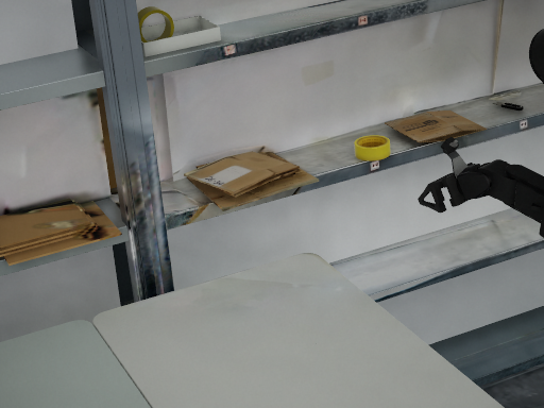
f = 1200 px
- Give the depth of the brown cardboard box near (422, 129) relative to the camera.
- Looking through the camera, the brown cardboard box near (422, 129) is about 3.32m away.
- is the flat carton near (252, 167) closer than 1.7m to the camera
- no
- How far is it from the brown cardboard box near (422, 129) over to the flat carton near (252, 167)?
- The estimated distance from the flat carton near (252, 167) to the brown cardboard box near (422, 129) is 0.53m.
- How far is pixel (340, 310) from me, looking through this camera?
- The z-distance from the camera to pixel (340, 310) is 2.76m.
